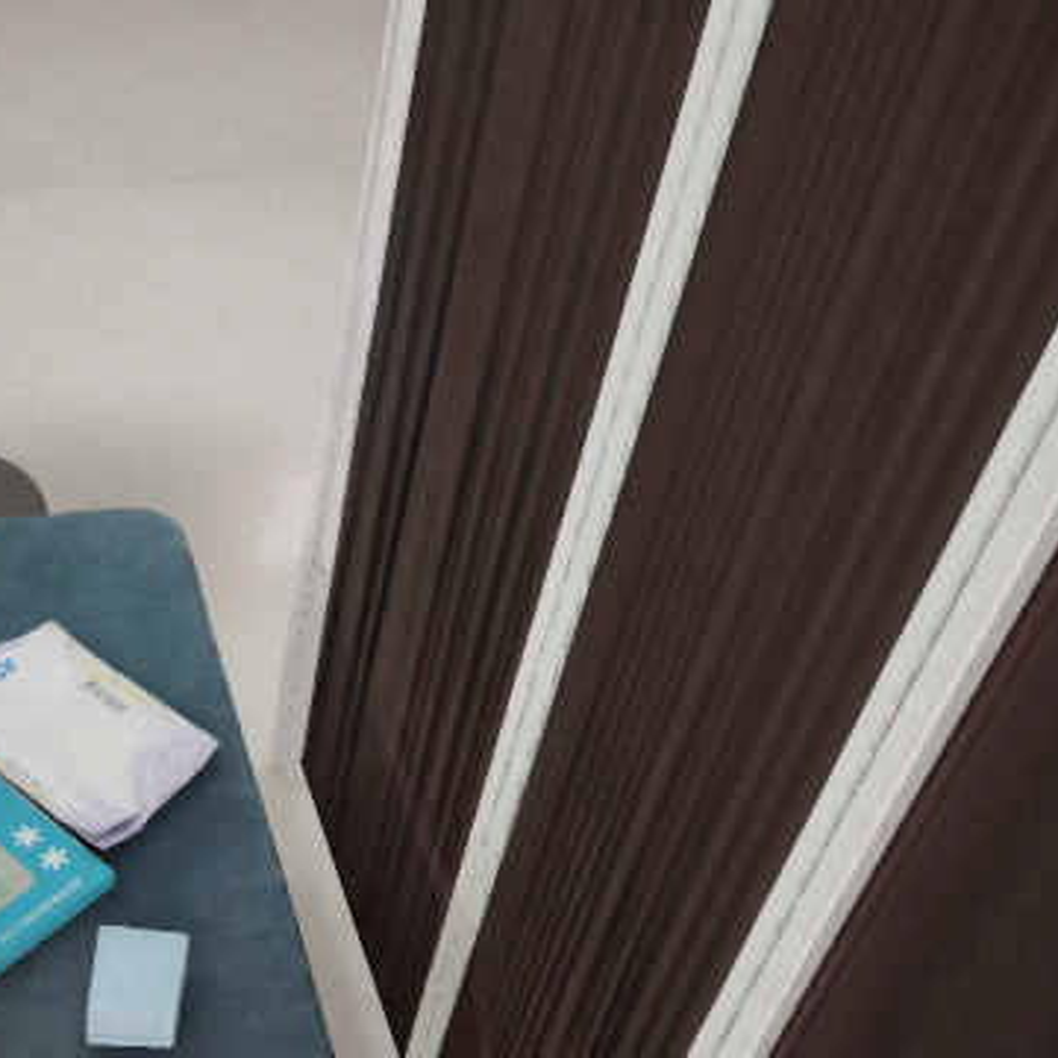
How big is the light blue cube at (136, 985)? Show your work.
Physical size: about 9.1 cm
Edges: (129, 1046), (143, 929)
Size in pixels = sqrt((143 - 129)^2 + (1046 - 929)^2) = 118 px
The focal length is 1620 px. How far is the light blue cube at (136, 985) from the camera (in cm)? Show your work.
Depth = focal length * physical size / size in pixels = 1620 * 9.1 / 118 = 124.9 cm
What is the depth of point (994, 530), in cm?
65.1
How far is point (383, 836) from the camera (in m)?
2.058
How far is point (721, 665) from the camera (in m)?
1.011
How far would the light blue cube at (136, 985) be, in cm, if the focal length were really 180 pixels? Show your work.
Depth = focal length * physical size / size in pixels = 180 * 9.1 / 118 = 13.9 cm
